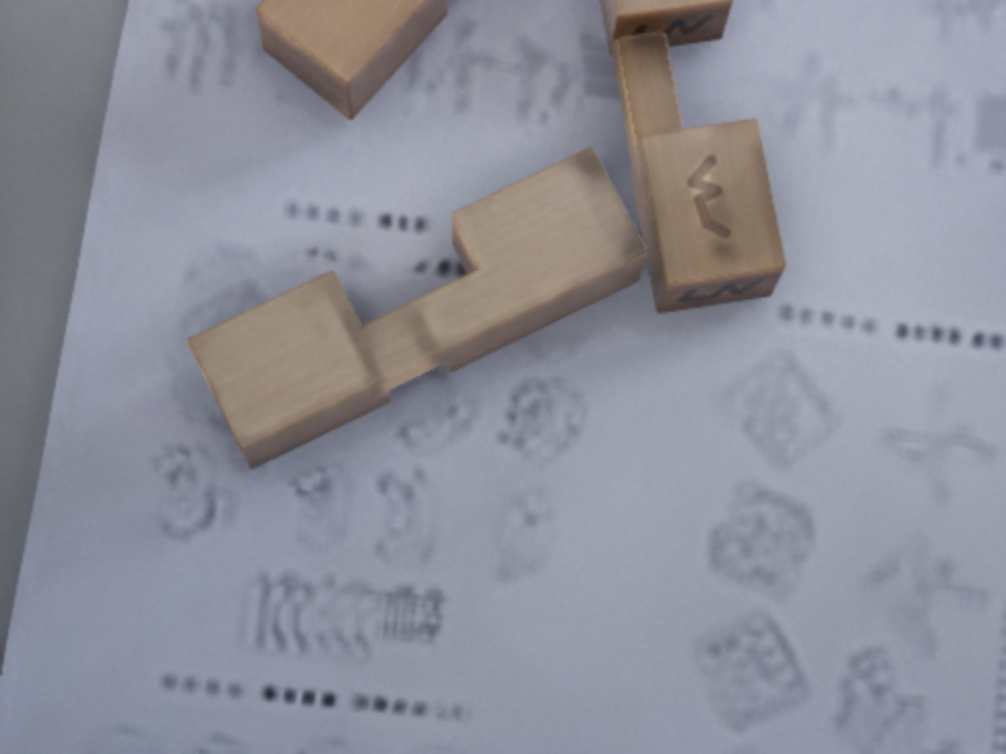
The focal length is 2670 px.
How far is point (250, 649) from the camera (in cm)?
41.5
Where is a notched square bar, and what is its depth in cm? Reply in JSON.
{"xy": [569, 232], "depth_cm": 41.6}
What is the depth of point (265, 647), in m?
0.415
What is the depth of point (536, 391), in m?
0.430
